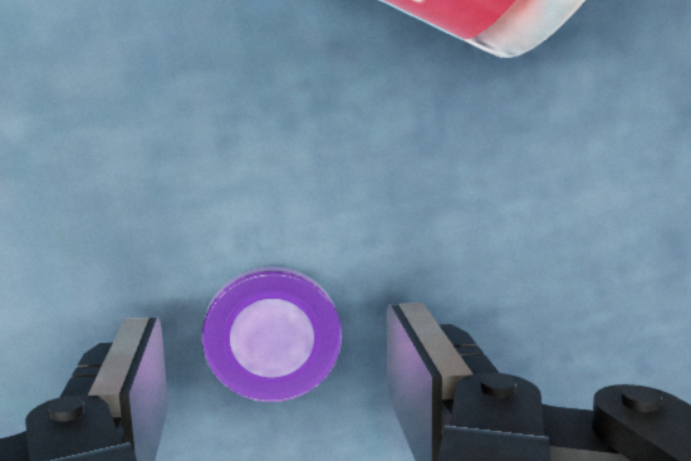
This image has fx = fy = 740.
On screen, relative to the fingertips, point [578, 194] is higher.
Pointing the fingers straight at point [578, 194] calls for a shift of 2.5 inches to the right and 1.3 inches up.
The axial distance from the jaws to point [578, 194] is 0.6 inches.
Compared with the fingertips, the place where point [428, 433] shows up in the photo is lower.
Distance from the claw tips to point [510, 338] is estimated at 2.2 inches.
